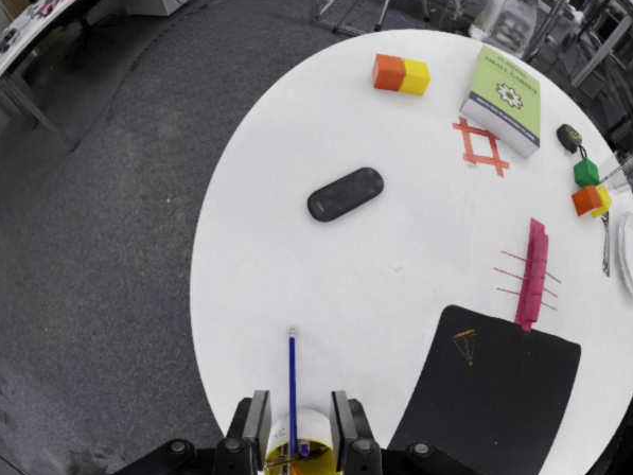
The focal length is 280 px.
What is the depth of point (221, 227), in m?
0.386
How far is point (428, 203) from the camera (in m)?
0.406
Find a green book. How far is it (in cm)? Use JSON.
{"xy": [504, 103], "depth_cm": 44.0}
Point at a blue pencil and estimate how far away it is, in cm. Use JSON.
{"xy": [294, 423], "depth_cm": 21.9}
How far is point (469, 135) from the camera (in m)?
0.458
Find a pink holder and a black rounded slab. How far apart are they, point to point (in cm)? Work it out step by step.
Pink holder: at (539, 244), depth ≈ 36.0 cm
Black rounded slab: at (346, 199), depth ≈ 39.6 cm
Difference across the image ≈ 34.8 cm
Depth difference = 39.6 − 36.0 = 3.6 cm
Total distance = √(difference across the image² + depth difference²) = √(34.8² + 3.6²) = 35.0 cm
